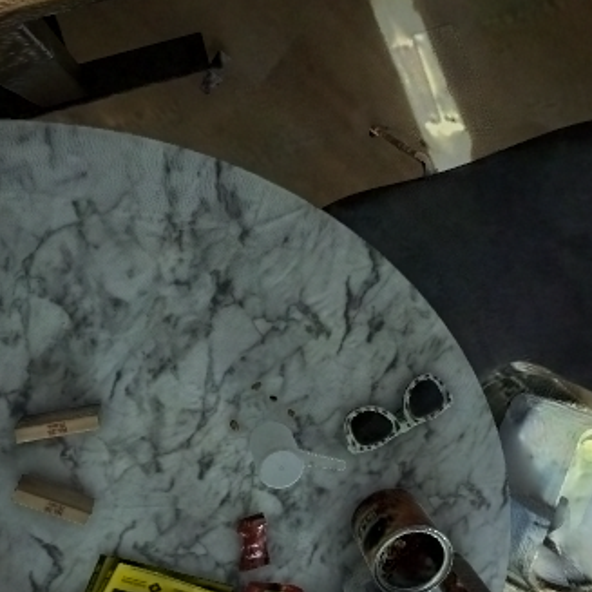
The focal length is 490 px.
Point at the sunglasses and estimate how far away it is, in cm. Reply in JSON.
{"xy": [362, 433], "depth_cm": 49.5}
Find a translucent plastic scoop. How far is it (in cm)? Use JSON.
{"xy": [283, 449], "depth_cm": 45.2}
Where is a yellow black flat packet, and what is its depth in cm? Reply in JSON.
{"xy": [102, 563], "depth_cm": 51.3}
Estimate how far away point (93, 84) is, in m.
0.960
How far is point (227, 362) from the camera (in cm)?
47.4
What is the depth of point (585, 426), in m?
1.202
